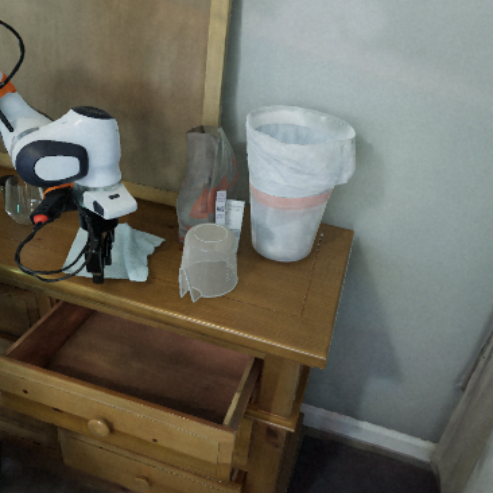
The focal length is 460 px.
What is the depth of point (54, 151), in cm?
74.8
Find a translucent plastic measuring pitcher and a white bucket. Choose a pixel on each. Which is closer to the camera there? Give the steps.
Translucent plastic measuring pitcher: at (220, 264), depth ≈ 95.2 cm
White bucket: at (290, 245), depth ≈ 108.8 cm
Compare the depths: 95.2 < 108.8
Closer: translucent plastic measuring pitcher
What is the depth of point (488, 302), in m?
1.304
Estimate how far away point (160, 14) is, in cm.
109.4
